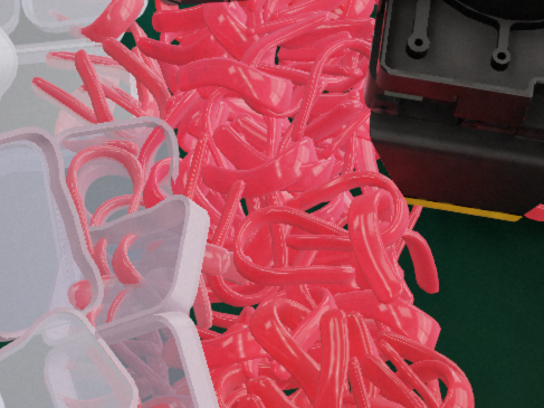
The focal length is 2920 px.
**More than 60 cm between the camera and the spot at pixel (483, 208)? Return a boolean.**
true

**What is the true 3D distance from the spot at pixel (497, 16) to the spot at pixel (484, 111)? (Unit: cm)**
Straight line: 2.6 cm.

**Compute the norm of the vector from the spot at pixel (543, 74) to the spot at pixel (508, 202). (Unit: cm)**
Estimated: 5.9 cm.

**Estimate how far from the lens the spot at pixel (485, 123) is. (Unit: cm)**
I'd estimate 80.2 cm.

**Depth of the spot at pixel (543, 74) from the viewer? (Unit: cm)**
78.4 cm from the camera.

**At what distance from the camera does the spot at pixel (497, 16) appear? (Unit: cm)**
That's 78.6 cm.

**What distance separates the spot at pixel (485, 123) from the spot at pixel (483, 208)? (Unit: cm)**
Just about 4.3 cm.

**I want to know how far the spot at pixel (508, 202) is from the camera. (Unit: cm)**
The camera is 83.2 cm from the spot at pixel (508, 202).

